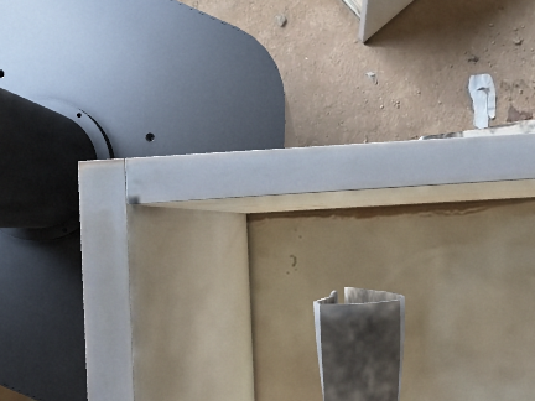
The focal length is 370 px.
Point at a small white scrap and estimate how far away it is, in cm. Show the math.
Position in the image: (479, 97)
Edge pixels: (479, 74), (487, 124)
Apparent size = √((487 - 479)² + (124 - 74)²) = 51 px
True size ≈ 12.7 cm
Depth = focal length × true size / apparent size = 370 × 12.7 / 51 = 92.1 cm
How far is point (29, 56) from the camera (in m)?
0.51
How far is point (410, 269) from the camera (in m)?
0.36
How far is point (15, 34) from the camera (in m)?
0.52
